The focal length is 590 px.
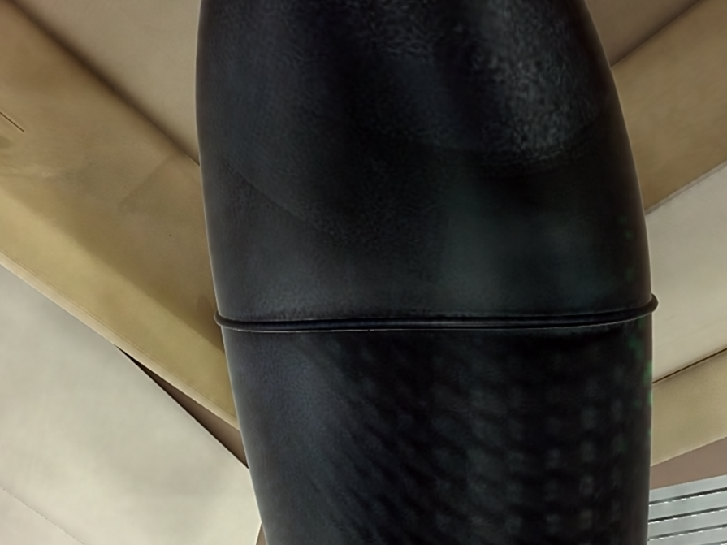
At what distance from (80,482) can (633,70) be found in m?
0.348

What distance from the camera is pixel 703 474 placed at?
1.285 feet

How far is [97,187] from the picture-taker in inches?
10.20

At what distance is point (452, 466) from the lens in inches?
3.54

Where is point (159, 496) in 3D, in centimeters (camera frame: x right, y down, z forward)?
(-12.7, 14.1, 38.0)

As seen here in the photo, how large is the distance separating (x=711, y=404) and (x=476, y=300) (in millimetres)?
310

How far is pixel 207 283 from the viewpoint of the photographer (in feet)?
0.900

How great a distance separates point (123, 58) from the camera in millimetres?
288

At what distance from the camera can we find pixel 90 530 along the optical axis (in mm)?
332

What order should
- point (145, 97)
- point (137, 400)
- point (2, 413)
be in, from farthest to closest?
point (137, 400), point (2, 413), point (145, 97)

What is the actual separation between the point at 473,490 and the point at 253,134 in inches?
2.45

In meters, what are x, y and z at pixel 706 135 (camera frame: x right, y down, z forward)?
(0.101, -0.040, 0.168)

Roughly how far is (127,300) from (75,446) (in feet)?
0.509

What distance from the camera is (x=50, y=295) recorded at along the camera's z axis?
0.219 m

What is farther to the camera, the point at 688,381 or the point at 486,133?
the point at 688,381

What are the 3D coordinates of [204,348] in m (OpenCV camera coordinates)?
(-0.066, 0.032, 0.253)

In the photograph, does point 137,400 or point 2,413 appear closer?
point 2,413

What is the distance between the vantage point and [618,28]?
9.58 inches

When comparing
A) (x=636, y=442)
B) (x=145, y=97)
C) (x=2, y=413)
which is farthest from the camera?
(x=2, y=413)

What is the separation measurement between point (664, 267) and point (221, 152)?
0.167m

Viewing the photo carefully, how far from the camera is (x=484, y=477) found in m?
0.089

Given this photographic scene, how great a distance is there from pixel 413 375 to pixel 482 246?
23mm

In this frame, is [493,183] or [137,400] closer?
[493,183]
